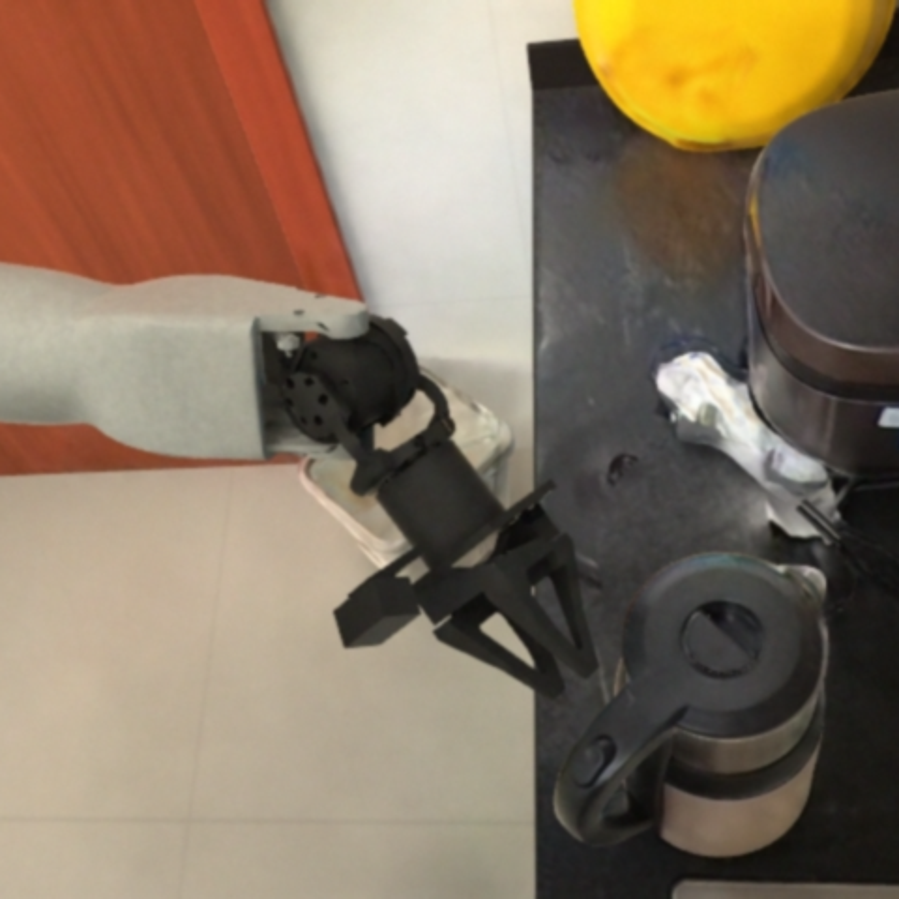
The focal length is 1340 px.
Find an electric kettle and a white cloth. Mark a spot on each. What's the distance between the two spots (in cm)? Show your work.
Electric kettle: pixel (744, 718), depth ≈ 81.4 cm
White cloth: pixel (707, 407), depth ≈ 117.6 cm
Difference in the image plane ≈ 21.0 cm
Depth difference = 117.6 − 81.4 = 36.2 cm
Straight-line distance = √(difference in the image plane² + depth difference²) = √(21.0² + 36.2²) = 41.9 cm
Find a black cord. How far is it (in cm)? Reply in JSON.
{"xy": [873, 545], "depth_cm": 110.6}
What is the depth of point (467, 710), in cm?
193.5
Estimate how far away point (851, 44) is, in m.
1.224
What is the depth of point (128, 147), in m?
1.544
